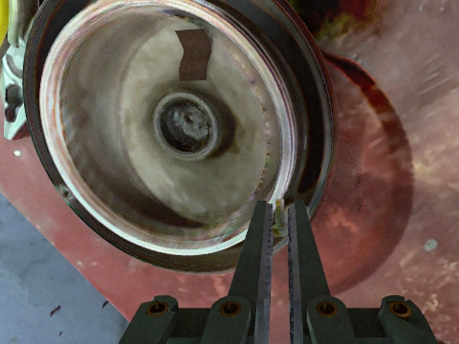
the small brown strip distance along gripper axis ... 6.9cm
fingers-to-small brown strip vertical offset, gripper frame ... up 8.3cm
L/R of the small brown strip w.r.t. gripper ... left
